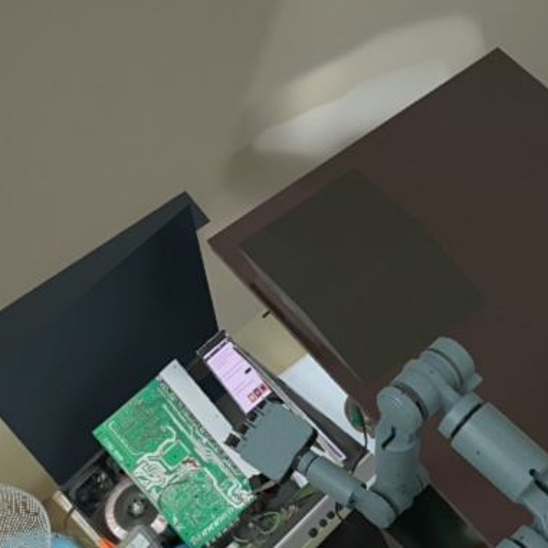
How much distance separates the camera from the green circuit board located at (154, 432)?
~263 cm

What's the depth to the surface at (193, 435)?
~263 cm

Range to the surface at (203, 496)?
~261 cm

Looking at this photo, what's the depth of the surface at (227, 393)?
~276 cm

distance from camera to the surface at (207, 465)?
~262 cm

